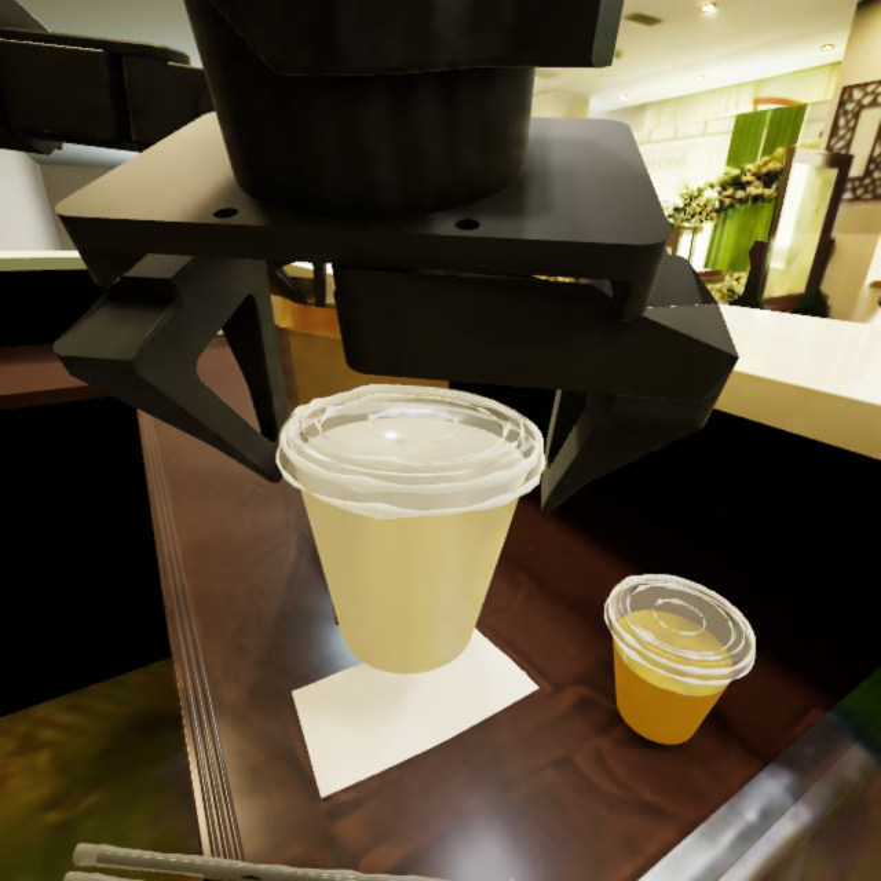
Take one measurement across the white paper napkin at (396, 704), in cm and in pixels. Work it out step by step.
True size ≈ 15.6 cm
Endpoints: (307, 744), (506, 656)
Size in the image = √((506 - 307)² + (744 - 656)²) = 218 px
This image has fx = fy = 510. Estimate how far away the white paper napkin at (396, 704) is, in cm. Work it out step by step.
Depth = focal length · true size / size in the image = 510 · 15.6 / 218 = 36.5 cm
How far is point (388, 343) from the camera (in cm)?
9.2
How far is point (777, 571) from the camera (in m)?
0.48
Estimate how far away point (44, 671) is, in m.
1.23
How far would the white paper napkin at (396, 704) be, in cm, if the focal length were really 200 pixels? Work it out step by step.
Depth = focal length · true size / size in the image = 200 · 15.6 / 218 = 14.3 cm
